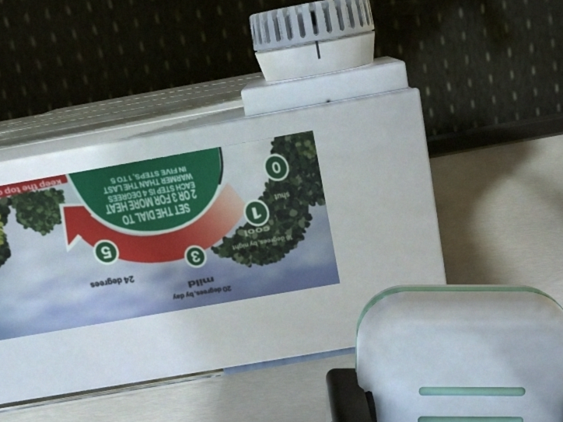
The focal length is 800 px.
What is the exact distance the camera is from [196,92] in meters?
0.65

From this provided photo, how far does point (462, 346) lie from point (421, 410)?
0.049ft

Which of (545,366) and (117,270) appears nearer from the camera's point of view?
(545,366)

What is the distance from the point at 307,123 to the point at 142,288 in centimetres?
11.2

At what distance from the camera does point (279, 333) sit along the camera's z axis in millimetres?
393

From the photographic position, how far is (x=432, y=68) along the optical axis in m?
0.94

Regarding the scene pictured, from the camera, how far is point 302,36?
1.230 ft

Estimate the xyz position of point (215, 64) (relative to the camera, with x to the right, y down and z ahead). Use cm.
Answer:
(-7.7, -17.3, 95.0)

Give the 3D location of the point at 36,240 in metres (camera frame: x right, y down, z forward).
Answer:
(-0.117, 0.014, 0.384)

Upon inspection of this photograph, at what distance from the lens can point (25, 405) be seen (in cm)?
40.7

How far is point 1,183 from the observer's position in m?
0.38

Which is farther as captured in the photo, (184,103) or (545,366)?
(184,103)

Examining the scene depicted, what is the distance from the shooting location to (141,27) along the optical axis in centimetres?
94.4

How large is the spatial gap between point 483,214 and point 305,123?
273mm

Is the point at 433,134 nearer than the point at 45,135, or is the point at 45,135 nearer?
the point at 45,135

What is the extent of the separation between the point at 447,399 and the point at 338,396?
0.81 inches

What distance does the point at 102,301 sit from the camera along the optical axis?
1.280ft
